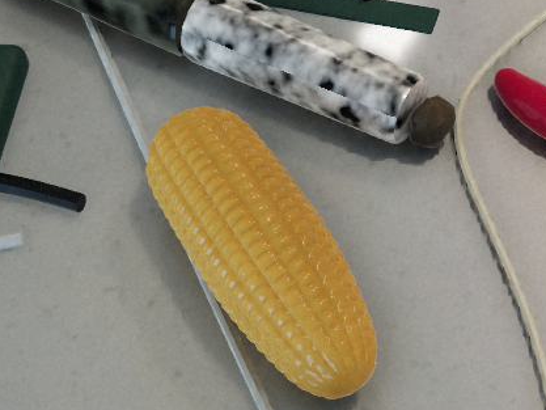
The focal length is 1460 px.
In camera coordinates, the yellow corn seen at (x=246, y=273) has a depth of 45 centimeters.
The distance from the yellow corn seen at (x=246, y=273) to the surface at (x=385, y=260) is 6 centimeters.
The surface at (x=385, y=260) appears at a camera distance of 49 centimeters.
The segment joining the surface at (x=453, y=60) and the surface at (x=322, y=406) has a length of 14 centimeters.
From the lens, the surface at (x=255, y=62) is about 51 centimeters away.
The picture puts the surface at (x=453, y=60) at a depth of 53 centimeters.
